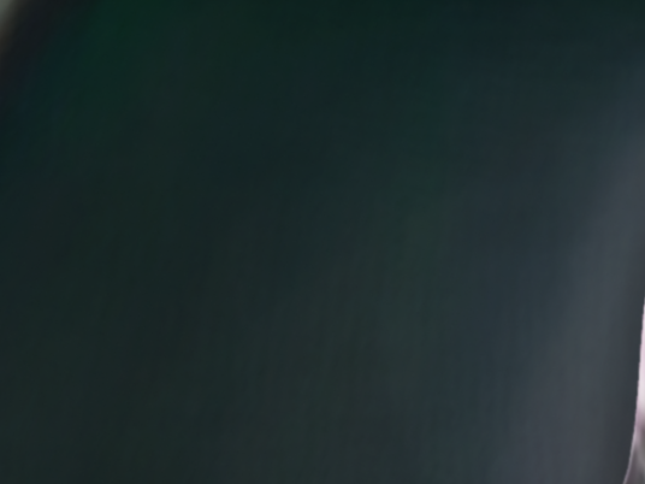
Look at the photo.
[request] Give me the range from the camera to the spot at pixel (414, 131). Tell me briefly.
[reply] About 0.273 metres.
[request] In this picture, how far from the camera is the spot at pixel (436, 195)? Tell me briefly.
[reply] About 0.267 metres.
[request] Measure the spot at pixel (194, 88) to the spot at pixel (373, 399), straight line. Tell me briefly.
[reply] Estimated: 0.072 metres.
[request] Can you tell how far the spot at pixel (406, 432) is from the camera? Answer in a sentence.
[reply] Its depth is about 0.247 metres.
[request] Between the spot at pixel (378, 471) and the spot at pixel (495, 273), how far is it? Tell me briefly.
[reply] 0.043 metres
